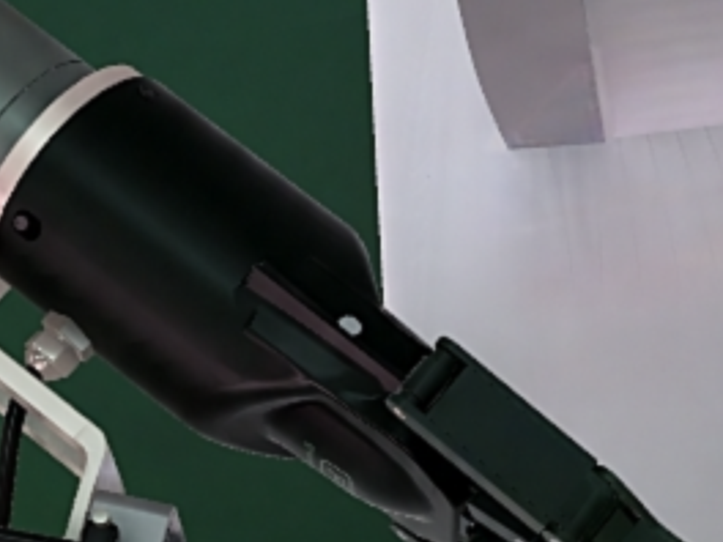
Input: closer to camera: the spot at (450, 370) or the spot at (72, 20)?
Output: the spot at (450, 370)
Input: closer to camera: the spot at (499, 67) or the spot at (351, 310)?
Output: the spot at (351, 310)
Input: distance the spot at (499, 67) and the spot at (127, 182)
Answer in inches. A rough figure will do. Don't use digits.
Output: twenty-five inches
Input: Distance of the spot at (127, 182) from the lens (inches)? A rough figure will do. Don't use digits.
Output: twenty-seven inches
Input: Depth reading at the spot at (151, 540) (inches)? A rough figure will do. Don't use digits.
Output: twenty-six inches
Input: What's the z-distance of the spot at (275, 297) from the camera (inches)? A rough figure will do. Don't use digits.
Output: twenty-six inches
